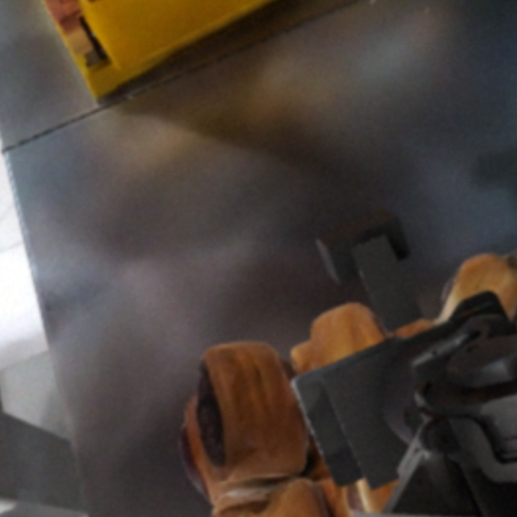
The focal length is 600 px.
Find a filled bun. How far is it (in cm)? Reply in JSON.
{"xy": [254, 504], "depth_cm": 48.8}
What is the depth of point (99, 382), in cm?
62.8
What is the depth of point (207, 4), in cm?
75.9
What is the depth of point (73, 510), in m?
0.939
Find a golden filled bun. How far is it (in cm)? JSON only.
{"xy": [232, 419], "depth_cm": 48.5}
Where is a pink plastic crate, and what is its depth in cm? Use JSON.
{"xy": [65, 8], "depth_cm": 69.6}
